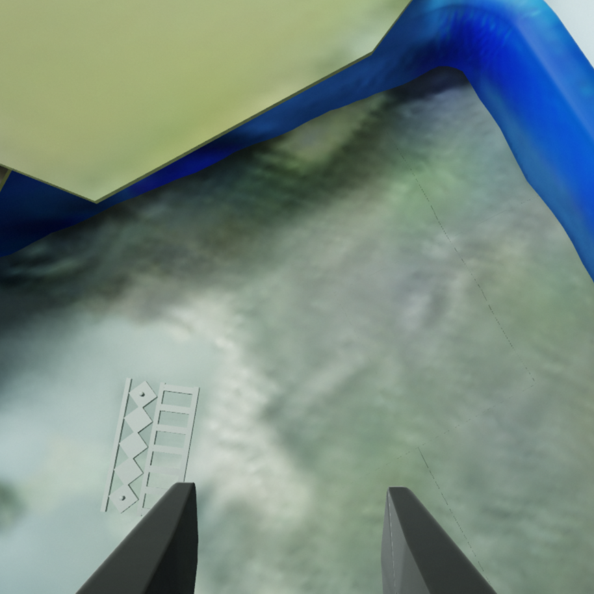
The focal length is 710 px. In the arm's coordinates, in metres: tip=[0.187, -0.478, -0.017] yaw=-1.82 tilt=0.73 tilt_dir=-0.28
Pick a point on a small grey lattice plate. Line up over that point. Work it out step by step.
Small grey lattice plate: at (144, 399)
Going straight down, the gripper lands at: (284, 503)
Offset right in the image ≈ -0.031 m
Offset up in the image ≈ 0.021 m
Image right, in the arm's axes = (cos(yaw), sin(yaw)) = (cos(-1.82), sin(-1.82)) = (-0.247, -0.969)
Image up, in the arm's axes = (-sin(yaw), cos(yaw)) = (0.969, -0.247)
Move = offset right · image right + offset up · image up = -0.031 · (-0.247, -0.969) + 0.021 · (0.969, -0.247) = (0.028, 0.025) m
Target = tip + move = (0.187, -0.478) + (0.028, 0.025) = (0.215, -0.453) m
Distance to move = √(0.028² + 0.025²) = 0.038 m
Lined up to begin with (within 0.02 m)? 0.038 ≥ 0.02, so no
